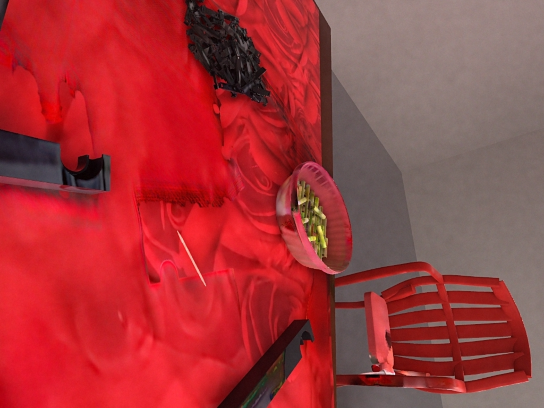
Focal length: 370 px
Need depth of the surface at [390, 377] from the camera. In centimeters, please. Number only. 122.5
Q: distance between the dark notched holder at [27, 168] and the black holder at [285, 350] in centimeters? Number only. 31.7
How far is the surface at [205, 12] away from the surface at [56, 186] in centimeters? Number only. 35.3
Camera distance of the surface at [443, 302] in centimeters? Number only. 145.2
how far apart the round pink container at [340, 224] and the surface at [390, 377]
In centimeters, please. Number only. 85.4
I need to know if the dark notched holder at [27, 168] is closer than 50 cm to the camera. Yes
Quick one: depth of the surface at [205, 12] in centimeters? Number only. 50.2
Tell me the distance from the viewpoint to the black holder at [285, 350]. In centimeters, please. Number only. 42.1
